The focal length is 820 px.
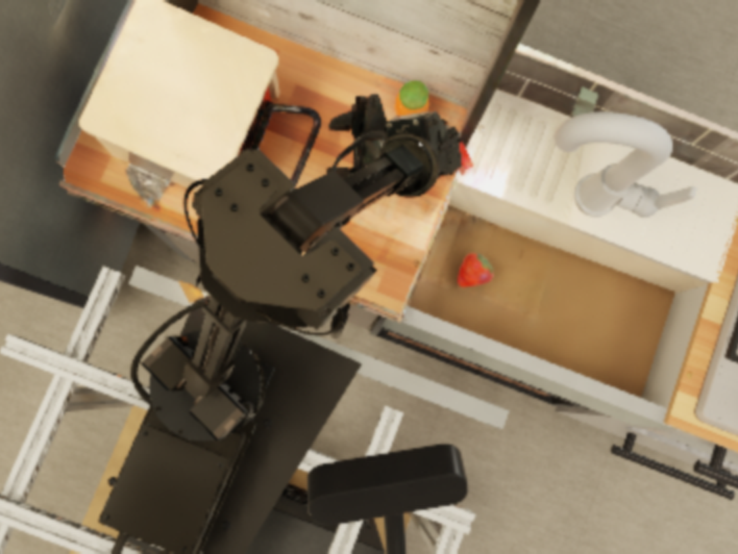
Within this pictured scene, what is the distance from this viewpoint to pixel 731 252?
0.915 meters

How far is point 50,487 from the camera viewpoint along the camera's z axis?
1.360 meters

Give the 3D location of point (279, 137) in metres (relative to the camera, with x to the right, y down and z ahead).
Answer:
(-0.099, -0.154, 0.910)

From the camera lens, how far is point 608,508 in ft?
4.573

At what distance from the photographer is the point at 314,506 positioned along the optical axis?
1.487 ft

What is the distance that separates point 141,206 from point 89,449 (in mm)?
637

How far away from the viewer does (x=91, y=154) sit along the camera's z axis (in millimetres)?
898

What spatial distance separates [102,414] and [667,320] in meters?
0.913

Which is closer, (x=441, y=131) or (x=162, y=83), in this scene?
(x=441, y=131)

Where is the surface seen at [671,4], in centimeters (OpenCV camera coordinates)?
(57.1, -51.3, 152.6)

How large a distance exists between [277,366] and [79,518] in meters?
0.728

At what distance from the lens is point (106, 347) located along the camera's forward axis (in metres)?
1.395

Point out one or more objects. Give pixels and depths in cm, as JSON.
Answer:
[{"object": "tap spout", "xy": [660, 143], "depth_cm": 70.5}, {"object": "tap lever", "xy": [671, 199], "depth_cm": 82.9}, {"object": "red strawberry", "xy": [479, 264], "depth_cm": 96.8}]

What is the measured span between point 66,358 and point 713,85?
4.098 feet

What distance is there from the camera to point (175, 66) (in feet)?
2.663

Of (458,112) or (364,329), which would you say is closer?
(458,112)

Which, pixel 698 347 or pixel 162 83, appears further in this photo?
pixel 698 347

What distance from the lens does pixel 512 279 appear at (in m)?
1.014
